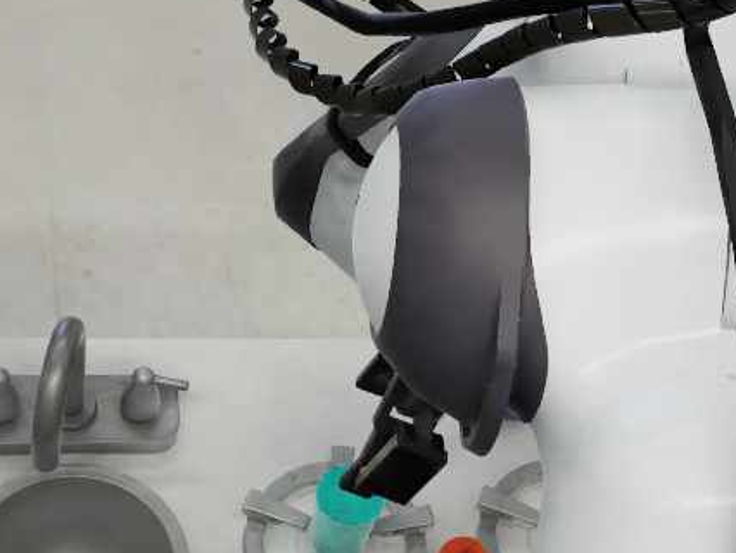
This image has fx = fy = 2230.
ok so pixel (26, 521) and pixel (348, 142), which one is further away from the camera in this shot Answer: pixel (26, 521)
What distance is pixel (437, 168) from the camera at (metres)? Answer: 0.688
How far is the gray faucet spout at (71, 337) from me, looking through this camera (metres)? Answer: 1.498
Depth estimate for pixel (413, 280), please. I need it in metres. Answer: 0.690
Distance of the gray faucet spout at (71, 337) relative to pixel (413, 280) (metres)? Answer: 0.836
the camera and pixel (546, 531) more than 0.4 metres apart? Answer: yes
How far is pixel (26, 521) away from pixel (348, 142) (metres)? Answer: 0.699
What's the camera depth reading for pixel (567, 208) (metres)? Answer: 0.684
